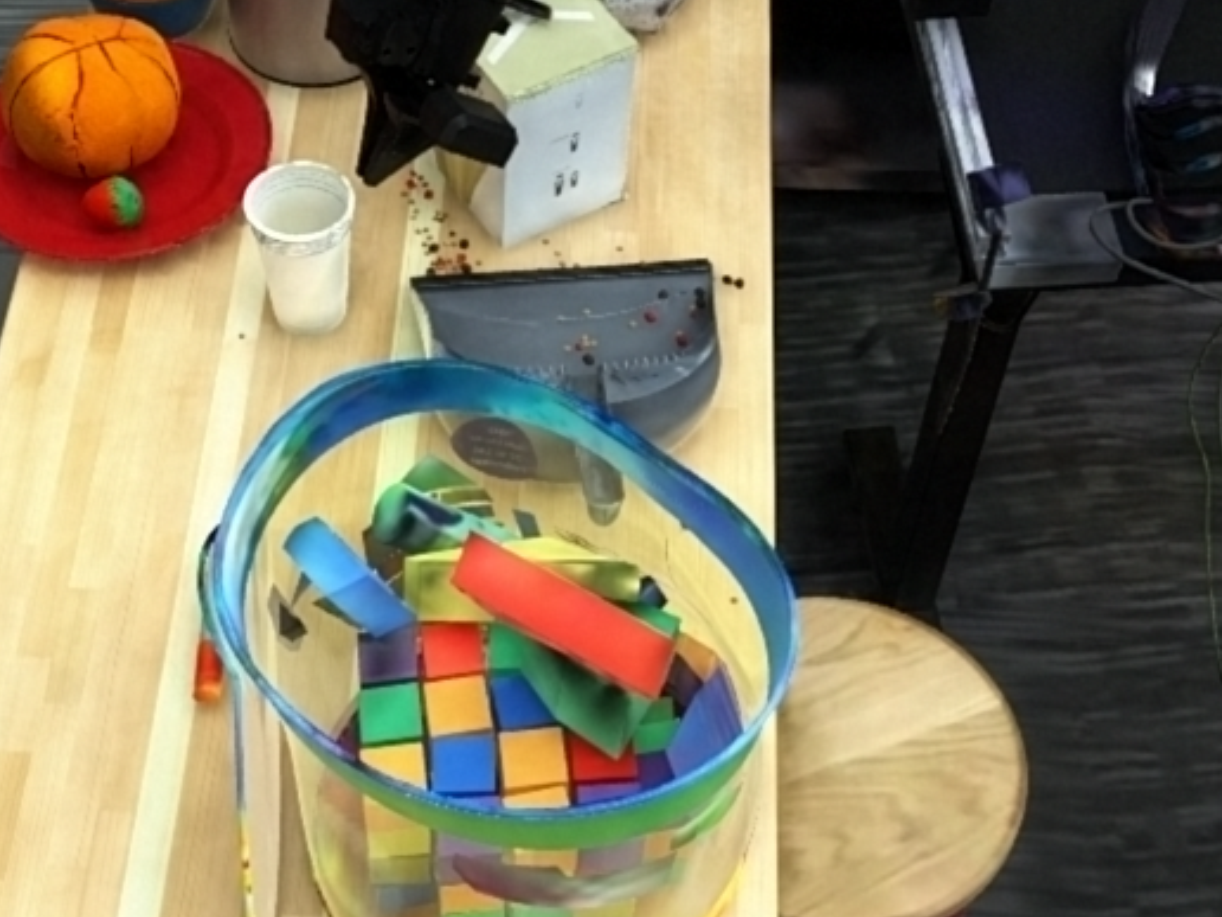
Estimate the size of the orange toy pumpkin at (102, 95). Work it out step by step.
Real span ~ 14.1 cm
Edge pixels: (0, 95), (179, 95)
Span in pixels = 179 - 0 = 179 px
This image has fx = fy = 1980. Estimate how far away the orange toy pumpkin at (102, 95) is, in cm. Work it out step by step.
Distance = focal length * real span / span in pixels = 1980 * 14.1 / 179 = 156.0 cm
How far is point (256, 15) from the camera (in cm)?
162.6
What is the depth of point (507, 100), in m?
1.43
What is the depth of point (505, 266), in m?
1.55
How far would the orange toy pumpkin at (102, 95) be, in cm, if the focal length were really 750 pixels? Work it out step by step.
Distance = focal length * real span / span in pixels = 750 * 14.1 / 179 = 59.1 cm
